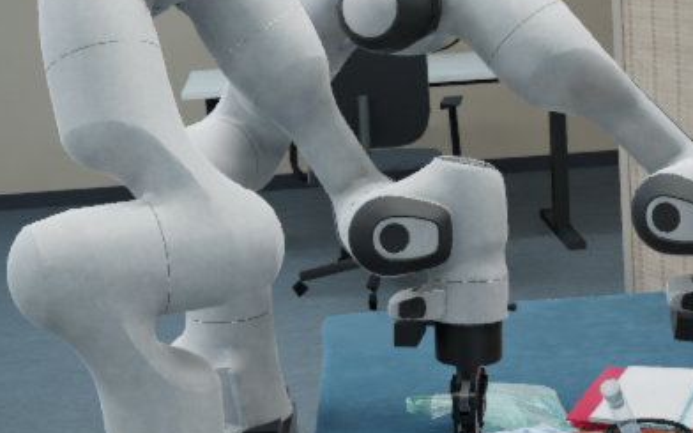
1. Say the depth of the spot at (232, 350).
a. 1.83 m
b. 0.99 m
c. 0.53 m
a
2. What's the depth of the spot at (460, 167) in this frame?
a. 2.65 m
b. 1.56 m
b
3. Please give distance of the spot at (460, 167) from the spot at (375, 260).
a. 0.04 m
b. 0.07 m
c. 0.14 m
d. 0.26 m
c
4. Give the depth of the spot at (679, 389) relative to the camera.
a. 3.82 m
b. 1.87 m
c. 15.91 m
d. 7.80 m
b
